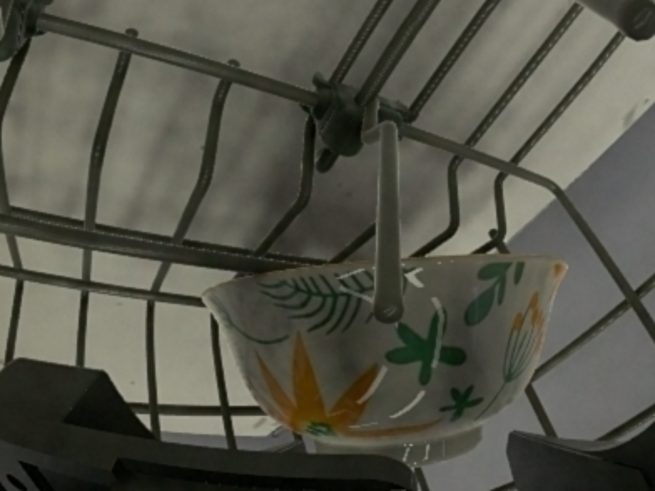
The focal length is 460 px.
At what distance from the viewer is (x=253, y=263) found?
0.108 metres

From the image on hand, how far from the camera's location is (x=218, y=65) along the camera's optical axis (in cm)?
11.0

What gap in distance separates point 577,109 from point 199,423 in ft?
1.302

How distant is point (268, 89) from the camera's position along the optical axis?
0.118 m

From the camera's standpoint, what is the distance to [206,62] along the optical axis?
0.109 meters

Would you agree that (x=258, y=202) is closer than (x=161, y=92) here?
No

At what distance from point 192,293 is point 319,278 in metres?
0.165

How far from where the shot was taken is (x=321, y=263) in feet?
0.572

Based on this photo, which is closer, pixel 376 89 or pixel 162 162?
pixel 376 89

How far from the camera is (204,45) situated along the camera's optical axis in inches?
5.64

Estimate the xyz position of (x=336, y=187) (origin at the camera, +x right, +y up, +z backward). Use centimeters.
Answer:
(0.4, 2.6, -20.7)

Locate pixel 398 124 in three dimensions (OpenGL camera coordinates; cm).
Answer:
(2.1, 3.6, -13.3)

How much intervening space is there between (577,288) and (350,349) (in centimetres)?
21.0

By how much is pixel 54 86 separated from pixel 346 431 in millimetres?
149

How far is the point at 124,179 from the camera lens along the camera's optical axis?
0.180 m

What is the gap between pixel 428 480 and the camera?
1.059 feet

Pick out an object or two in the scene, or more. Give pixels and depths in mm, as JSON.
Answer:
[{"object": "white bowl", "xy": [416, 366], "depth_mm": 102}, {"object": "grey wire dish rack", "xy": [5, 37], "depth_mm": 79}]
